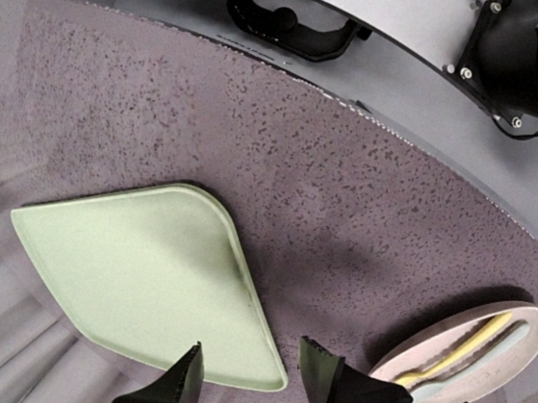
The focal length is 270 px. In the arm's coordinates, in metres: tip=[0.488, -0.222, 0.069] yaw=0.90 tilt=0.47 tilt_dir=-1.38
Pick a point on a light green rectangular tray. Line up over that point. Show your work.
Light green rectangular tray: pixel (186, 250)
Going straight down, the gripper lands at: (279, 272)
Gap right in the picture ~ -0.073 m
Gap up in the picture ~ 0.002 m
Picture right, in the arm's axes = (cos(yaw), sin(yaw)) = (cos(0.90), sin(0.90)) = (0.622, 0.783)
Picture up, in the arm's axes = (-sin(yaw), cos(yaw)) = (-0.783, 0.622)
Move = gap right * picture right + gap up * picture up = -0.073 * (0.622, 0.783) + 0.002 * (-0.783, 0.622) = (-0.047, -0.056) m
Target = tip + move = (0.488, -0.222) + (-0.047, -0.056) = (0.441, -0.278) m
Length of the move = sqrt((-0.047)**2 + (-0.056)**2) = 0.073 m
Lined up to begin with (within 0.02 m)? 0.073 >= 0.02, so no
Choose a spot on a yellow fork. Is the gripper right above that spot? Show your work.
Yellow fork: pixel (463, 349)
Going straight down, the gripper lands at: (279, 272)
Gap right in the picture ~ 0.174 m
Gap up in the picture ~ -0.058 m
Picture right, in the arm's axes = (cos(yaw), sin(yaw)) = (cos(0.90), sin(0.90)) = (0.622, 0.783)
Picture up, in the arm's axes = (-sin(yaw), cos(yaw)) = (-0.783, 0.622)
Move = gap right * picture right + gap up * picture up = 0.174 * (0.622, 0.783) + (-0.058) * (-0.783, 0.622) = (0.154, 0.100) m
Target = tip + move = (0.488, -0.222) + (0.154, 0.100) = (0.642, -0.122) m
Length of the move = sqrt(0.154**2 + 0.100**2) = 0.184 m
Lined up (within 0.02 m)? 0.184 >= 0.02, so no
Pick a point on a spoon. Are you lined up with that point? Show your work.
Spoon: pixel (436, 386)
Going straight down, the gripper lands at: (279, 272)
Gap right in the picture ~ 0.192 m
Gap up in the picture ~ -0.140 m
Picture right, in the arm's axes = (cos(yaw), sin(yaw)) = (cos(0.90), sin(0.90)) = (0.622, 0.783)
Picture up, in the arm's axes = (-sin(yaw), cos(yaw)) = (-0.783, 0.622)
Move = gap right * picture right + gap up * picture up = 0.192 * (0.622, 0.783) + (-0.140) * (-0.783, 0.622) = (0.229, 0.063) m
Target = tip + move = (0.488, -0.222) + (0.229, 0.063) = (0.717, -0.159) m
Length of the move = sqrt(0.229**2 + 0.063**2) = 0.238 m
Lined up (within 0.02 m)? 0.238 >= 0.02, so no
